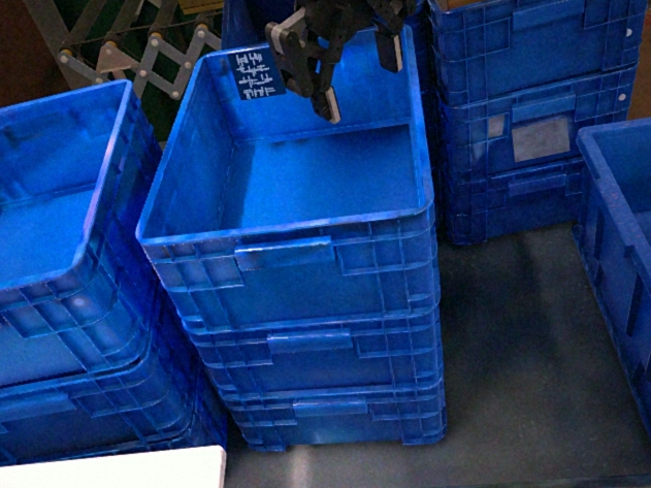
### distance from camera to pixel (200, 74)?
Roughly 897mm

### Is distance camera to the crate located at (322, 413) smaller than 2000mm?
Yes

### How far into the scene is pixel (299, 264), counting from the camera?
Roughly 649mm

